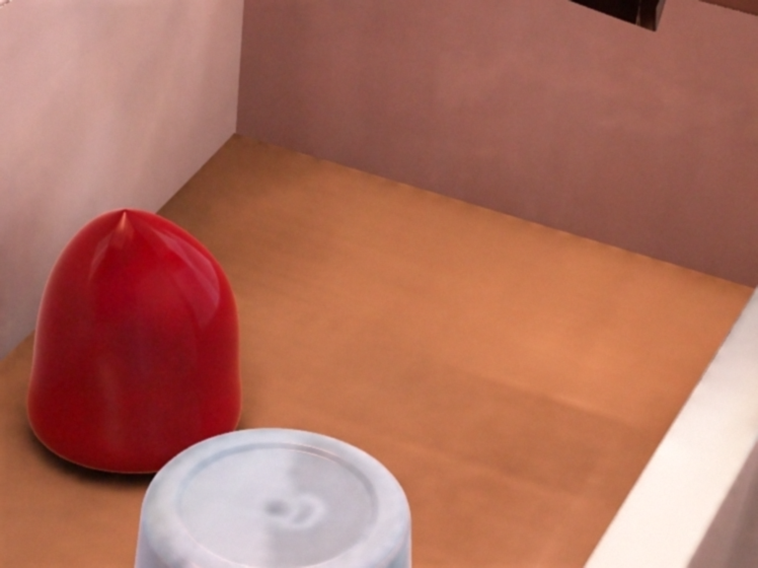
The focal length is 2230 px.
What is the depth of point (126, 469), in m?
0.421
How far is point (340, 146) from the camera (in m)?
0.519
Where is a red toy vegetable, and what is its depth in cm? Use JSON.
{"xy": [135, 364], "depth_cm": 41.3}
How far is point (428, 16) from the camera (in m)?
0.492
